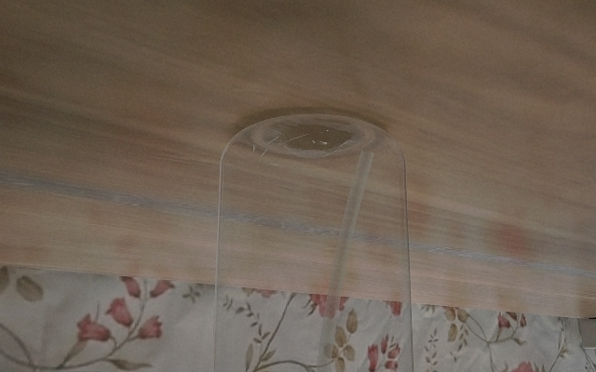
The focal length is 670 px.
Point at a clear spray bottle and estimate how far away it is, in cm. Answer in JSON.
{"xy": [343, 296], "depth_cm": 17.7}
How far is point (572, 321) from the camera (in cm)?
110.1
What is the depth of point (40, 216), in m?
0.34
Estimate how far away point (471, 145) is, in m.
0.23
